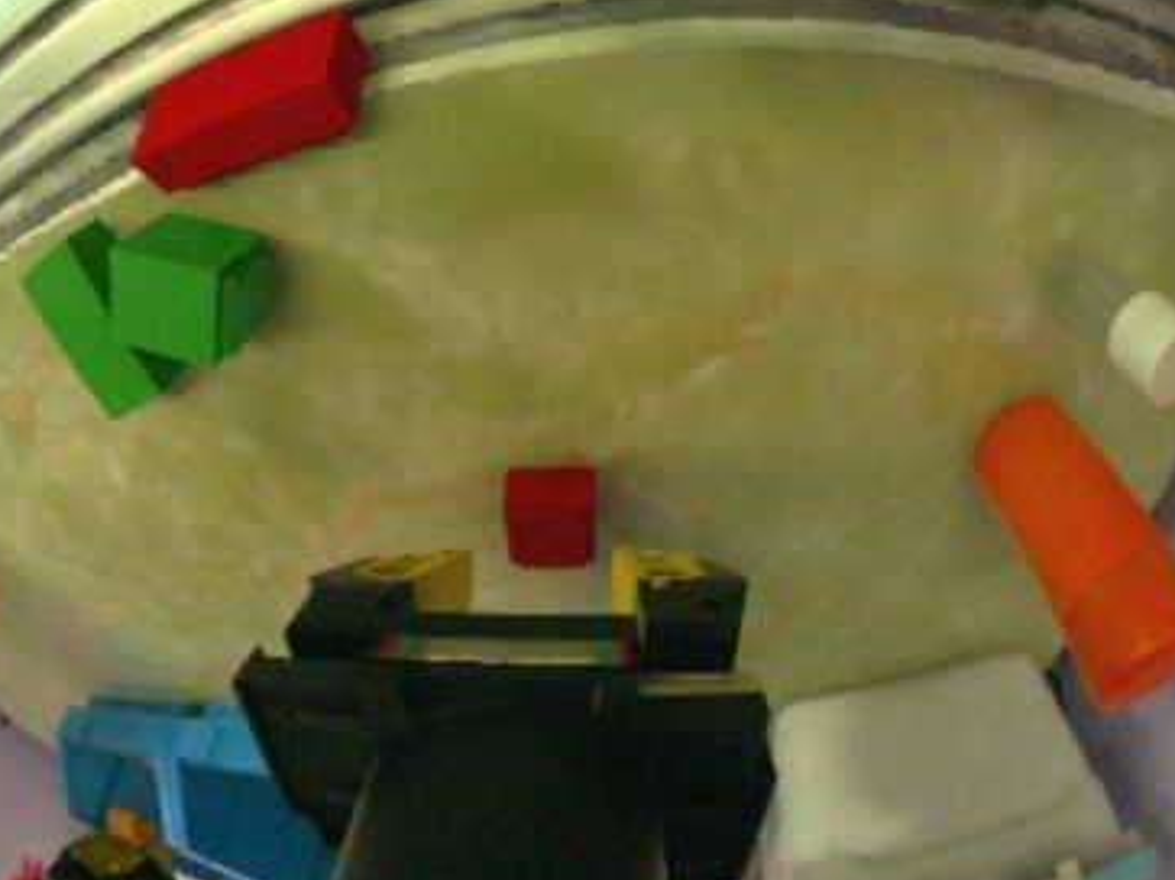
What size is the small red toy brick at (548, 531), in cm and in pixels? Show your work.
Real size ~ 3.7 cm
Edge pixels: (548, 465), (548, 568)
Apparent size = 568 - 465 = 103 px
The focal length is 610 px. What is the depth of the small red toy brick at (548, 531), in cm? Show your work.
Distance = focal length * real size / apparent size = 610 * 3.7 / 103 = 21.9 cm
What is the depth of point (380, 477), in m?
0.23
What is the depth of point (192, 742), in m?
0.33
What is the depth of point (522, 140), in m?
0.14
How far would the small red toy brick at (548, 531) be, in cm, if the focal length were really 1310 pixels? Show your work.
Distance = focal length * real size / apparent size = 1310 * 3.7 / 103 = 47.1 cm
